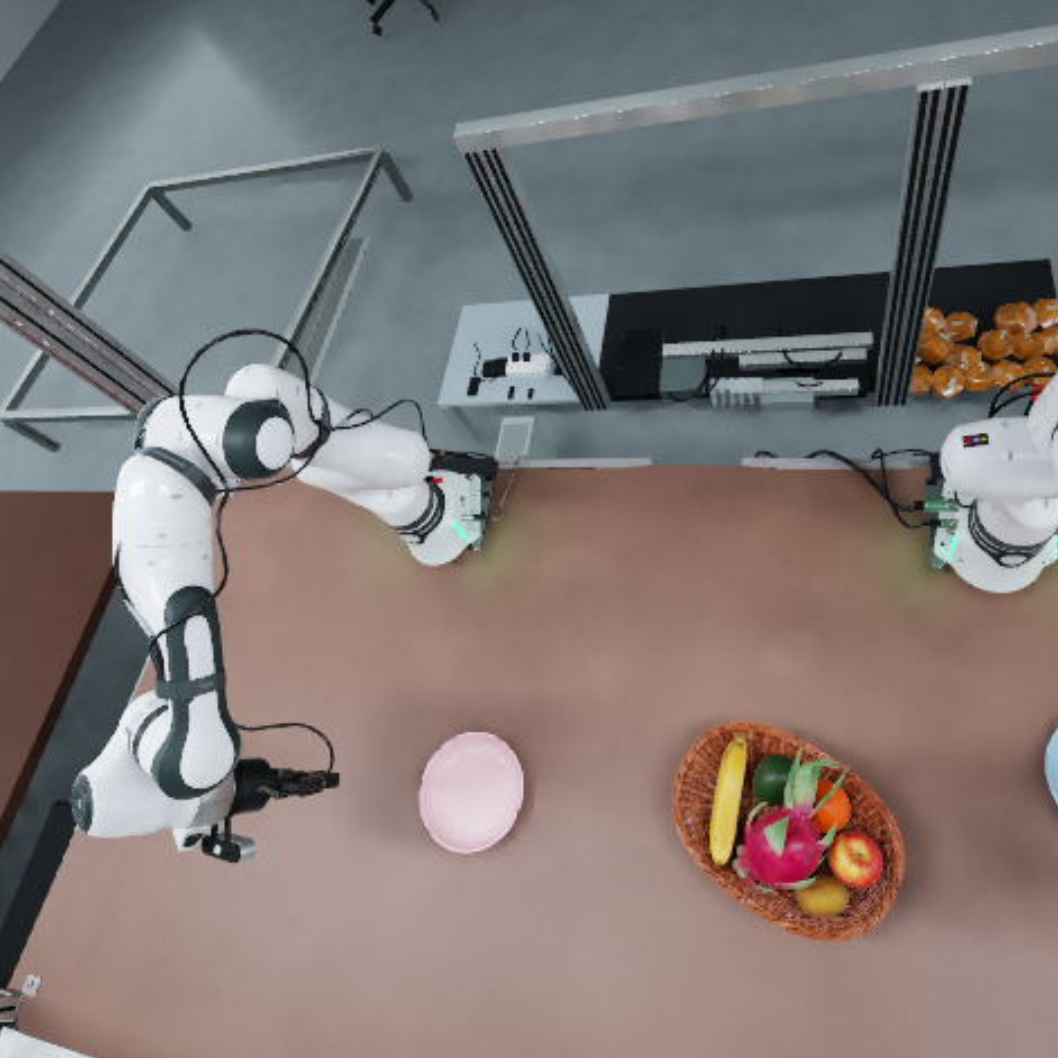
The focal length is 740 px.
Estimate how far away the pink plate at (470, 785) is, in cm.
139.4
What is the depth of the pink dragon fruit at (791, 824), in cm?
109.7
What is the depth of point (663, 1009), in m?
1.112
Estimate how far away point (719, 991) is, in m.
1.103
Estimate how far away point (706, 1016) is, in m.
1.094
